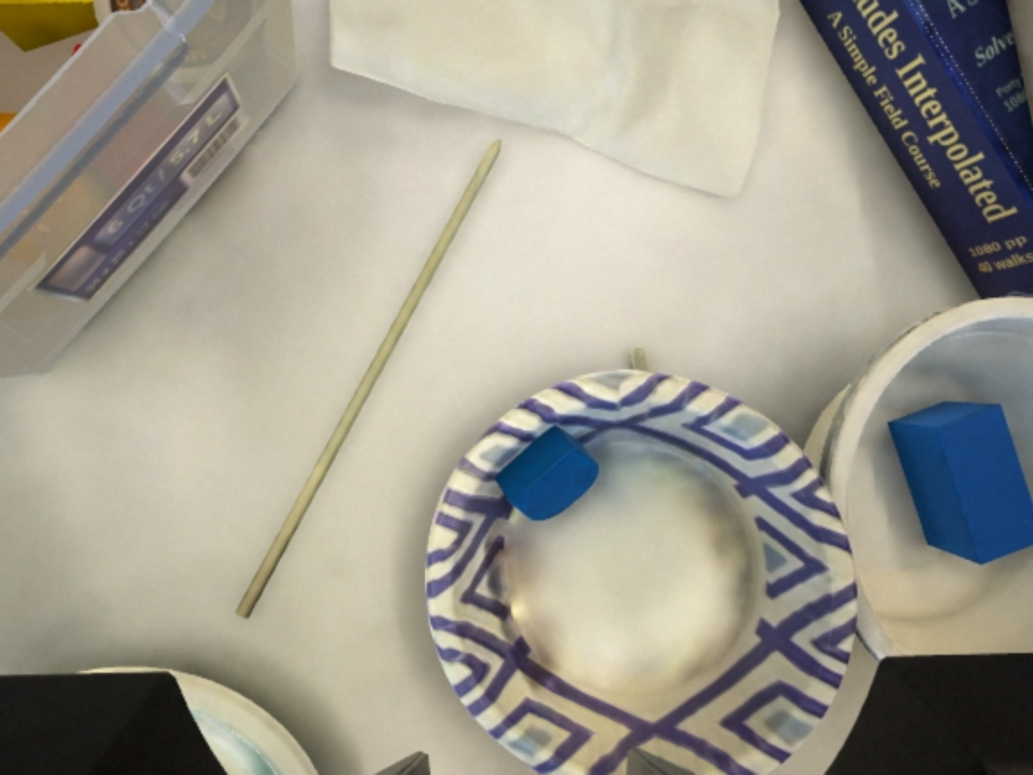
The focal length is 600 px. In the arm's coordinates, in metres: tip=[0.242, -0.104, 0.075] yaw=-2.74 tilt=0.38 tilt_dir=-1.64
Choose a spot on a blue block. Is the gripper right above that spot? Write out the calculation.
Blue block: pixel (969, 458)
Going straight down, the gripper lands at: (482, 624)
Offset right in the image ≈ 0.199 m
Offset up in the image ≈ 0.054 m
Image right, in the arm's axes = (cos(yaw), sin(yaw)) = (cos(-2.74), sin(-2.74)) = (-0.920, -0.391)
Image up, in the arm's axes = (-sin(yaw), cos(yaw)) = (0.391, -0.920)
Move = offset right × image right + offset up × image up = 0.199 × (-0.920, -0.391) + 0.054 × (0.391, -0.920) = (-0.162, -0.127) m
Target = tip + move = (0.242, -0.104) + (-0.162, -0.127) = (0.080, -0.231) m
Distance to move = √((-0.162)² + (-0.127)²) = 0.206 m
Lined up (within 0.02 m)? 0.206 ≥ 0.02, so no
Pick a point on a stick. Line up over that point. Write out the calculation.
Stick: pixel (241, 610)
Going straight down, the gripper lands at: (482, 624)
Offset right in the image ≈ -0.092 m
Offset up in the image ≈ 0.006 m
Image right, in the arm's axes = (cos(yaw), sin(yaw)) = (cos(-2.74), sin(-2.74)) = (-0.920, -0.391)
Image up, in the arm's axes = (-sin(yaw), cos(yaw)) = (0.391, -0.920)
Move = offset right × image right + offset up × image up = -0.092 × (-0.920, -0.391) + 0.006 × (0.391, -0.920) = (0.087, 0.030) m
Target = tip + move = (0.242, -0.104) + (0.087, 0.030) = (0.329, -0.074) m
Distance to move = √(0.087² + 0.030²) = 0.092 m
Lined up already (within 0.02 m)? 0.092 ≥ 0.02, so no
